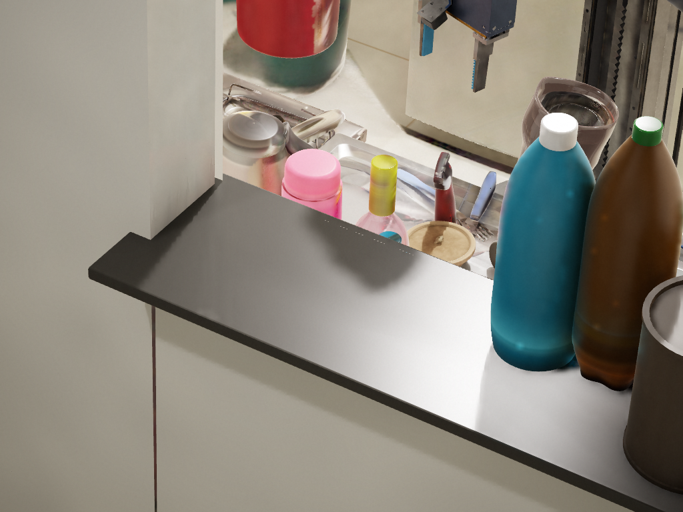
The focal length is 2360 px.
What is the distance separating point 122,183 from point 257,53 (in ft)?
7.590

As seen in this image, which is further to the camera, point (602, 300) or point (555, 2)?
point (555, 2)

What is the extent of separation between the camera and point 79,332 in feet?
9.382

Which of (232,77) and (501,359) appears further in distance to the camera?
(232,77)

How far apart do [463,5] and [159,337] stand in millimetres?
541

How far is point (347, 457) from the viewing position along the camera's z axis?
8.927 feet

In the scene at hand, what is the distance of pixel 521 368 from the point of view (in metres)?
2.543

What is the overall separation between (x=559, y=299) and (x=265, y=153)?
578mm

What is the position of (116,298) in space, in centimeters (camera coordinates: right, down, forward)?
(-26.6, 5.0, 278.9)

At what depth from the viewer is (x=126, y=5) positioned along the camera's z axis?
2527 mm

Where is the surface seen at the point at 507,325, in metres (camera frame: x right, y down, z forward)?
(0.177, 0.074, 2.513)

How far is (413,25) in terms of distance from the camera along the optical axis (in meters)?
4.811

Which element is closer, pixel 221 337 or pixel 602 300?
pixel 602 300

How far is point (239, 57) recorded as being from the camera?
196.19 inches

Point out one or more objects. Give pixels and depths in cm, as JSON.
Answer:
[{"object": "blue bottle", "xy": [527, 331], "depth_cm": 250.2}, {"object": "beige utensil", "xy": [309, 127], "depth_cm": 340.1}]

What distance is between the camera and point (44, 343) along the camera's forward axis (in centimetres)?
290.7

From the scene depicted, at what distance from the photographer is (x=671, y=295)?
2.383 metres

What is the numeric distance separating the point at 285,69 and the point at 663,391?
2.740 m
